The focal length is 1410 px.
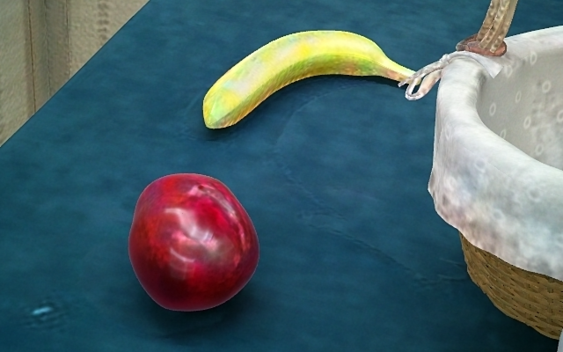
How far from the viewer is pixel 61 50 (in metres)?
1.786

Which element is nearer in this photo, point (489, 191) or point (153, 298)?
point (489, 191)

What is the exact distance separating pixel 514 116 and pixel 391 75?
0.933ft

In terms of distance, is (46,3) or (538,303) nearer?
(538,303)

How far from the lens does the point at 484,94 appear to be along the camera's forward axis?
0.820 metres

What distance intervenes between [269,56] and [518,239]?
0.408m

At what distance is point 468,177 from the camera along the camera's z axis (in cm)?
74.2

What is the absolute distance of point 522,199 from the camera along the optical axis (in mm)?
714

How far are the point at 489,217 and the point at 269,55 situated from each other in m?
0.394

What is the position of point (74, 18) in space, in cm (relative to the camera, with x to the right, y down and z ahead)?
(-25.9, -19.7, 176.3)

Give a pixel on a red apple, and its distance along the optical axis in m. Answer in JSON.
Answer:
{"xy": [197, 253], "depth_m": 0.809}

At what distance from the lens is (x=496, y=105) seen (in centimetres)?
83.6

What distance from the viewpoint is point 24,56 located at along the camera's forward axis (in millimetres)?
1758

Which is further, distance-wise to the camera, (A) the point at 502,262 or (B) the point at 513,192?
(A) the point at 502,262

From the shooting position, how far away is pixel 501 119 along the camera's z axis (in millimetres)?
845

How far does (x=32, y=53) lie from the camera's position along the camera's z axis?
176.7 cm

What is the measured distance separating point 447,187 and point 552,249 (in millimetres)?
72

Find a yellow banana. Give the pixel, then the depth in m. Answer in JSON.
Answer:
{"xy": [364, 61], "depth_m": 1.130}

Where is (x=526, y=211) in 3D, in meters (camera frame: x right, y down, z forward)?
(0.124, 0.018, 0.715)
